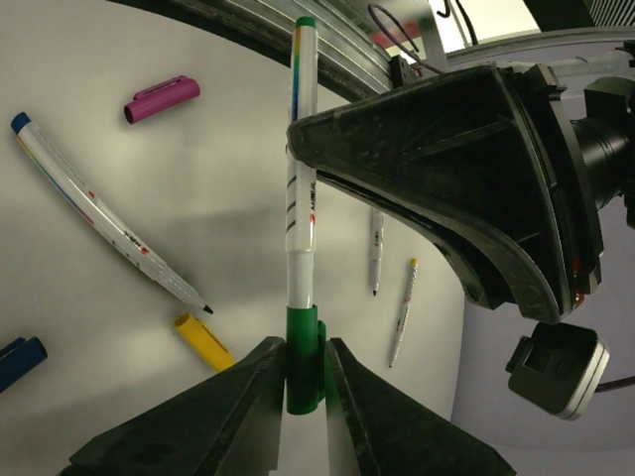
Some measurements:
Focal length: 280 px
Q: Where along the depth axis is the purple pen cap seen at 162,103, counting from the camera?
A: ~111 millimetres
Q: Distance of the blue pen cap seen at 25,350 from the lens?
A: ~61 millimetres
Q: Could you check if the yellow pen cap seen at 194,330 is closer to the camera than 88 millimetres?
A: No
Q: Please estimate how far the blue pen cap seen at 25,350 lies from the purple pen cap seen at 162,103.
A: ~127 millimetres
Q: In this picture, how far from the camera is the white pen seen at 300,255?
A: ~91 millimetres
